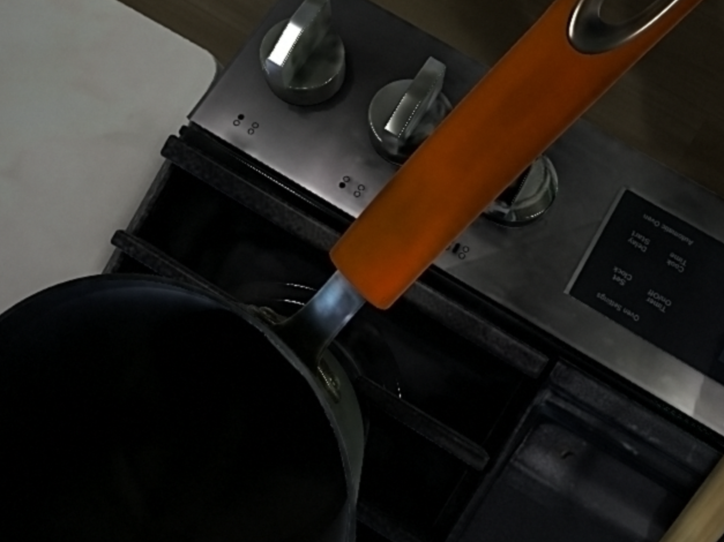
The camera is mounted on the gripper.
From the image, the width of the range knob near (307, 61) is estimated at 5.0 cm.
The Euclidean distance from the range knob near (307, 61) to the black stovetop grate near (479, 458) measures 25.2 cm.
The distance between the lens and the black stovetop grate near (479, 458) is 29.6 cm.
